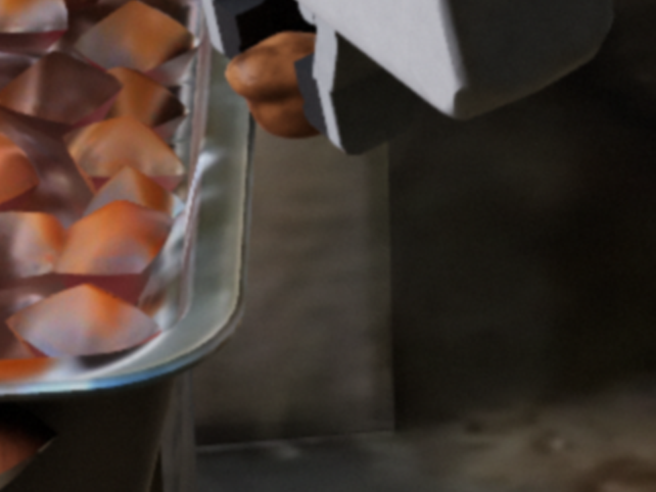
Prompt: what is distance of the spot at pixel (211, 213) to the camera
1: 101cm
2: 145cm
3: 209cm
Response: 1

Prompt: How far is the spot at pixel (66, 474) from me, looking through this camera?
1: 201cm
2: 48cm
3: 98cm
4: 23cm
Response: 3

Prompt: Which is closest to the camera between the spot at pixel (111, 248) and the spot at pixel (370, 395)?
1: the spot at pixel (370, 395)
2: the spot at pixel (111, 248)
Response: 2

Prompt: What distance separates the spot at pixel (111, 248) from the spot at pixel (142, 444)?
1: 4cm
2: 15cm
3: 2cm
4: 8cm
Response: 1

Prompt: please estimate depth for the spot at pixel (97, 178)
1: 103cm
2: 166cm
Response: 1

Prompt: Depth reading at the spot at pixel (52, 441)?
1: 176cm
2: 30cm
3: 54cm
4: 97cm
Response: 4

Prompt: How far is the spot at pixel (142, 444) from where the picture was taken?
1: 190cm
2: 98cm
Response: 2

